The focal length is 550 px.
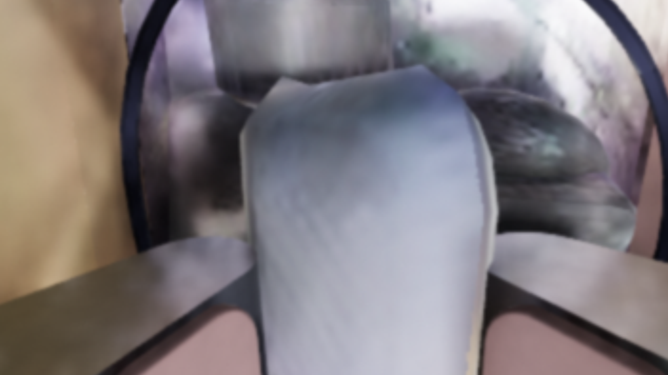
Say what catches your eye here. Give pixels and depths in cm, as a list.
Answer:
- rounded rectangular block (349,197): 7.7 cm

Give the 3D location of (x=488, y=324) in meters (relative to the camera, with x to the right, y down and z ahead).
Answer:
(0.024, 0.022, 0.086)

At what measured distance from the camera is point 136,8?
162mm

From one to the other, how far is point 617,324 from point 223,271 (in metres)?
0.056

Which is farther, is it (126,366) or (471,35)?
(471,35)

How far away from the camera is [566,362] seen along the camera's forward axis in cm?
7.1

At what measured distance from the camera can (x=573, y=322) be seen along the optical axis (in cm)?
7.2

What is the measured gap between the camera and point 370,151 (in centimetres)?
7.4

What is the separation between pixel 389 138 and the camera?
0.073m

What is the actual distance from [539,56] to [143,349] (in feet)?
0.510

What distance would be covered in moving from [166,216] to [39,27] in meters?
0.085

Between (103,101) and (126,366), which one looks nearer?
(126,366)

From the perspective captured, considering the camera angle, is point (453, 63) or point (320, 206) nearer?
point (320, 206)

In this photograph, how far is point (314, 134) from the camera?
0.082 meters

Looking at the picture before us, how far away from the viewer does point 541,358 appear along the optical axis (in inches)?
2.95

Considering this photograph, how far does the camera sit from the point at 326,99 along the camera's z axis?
8.6cm

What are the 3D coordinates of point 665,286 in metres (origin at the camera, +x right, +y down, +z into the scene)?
(0.047, 0.014, 0.078)

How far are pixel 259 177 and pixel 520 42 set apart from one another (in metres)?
0.120
